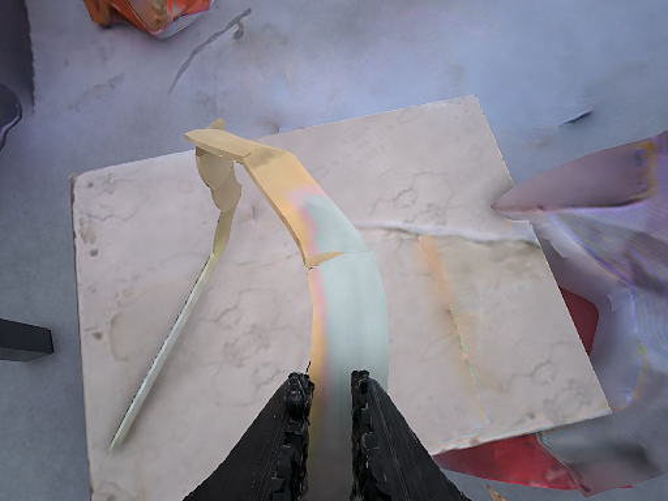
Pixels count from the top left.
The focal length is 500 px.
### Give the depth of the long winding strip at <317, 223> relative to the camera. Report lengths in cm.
11.0

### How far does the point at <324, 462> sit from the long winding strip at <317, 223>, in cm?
4.9

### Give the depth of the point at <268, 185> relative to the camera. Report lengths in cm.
12.5

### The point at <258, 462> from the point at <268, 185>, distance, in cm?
7.7

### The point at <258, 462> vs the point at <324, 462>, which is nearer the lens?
point at <258, 462>

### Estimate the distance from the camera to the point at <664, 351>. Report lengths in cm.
37.8

